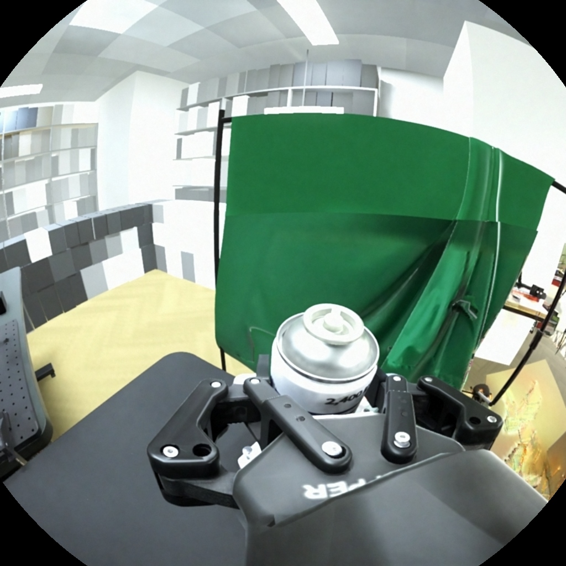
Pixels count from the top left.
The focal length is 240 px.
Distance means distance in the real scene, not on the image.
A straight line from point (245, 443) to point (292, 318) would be 264 mm long.
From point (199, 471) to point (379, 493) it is 53 mm.
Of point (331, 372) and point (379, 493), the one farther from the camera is point (331, 372).
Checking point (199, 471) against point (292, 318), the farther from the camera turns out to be point (292, 318).
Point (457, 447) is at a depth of 54 mm.
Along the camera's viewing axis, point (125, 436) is 251 mm out.
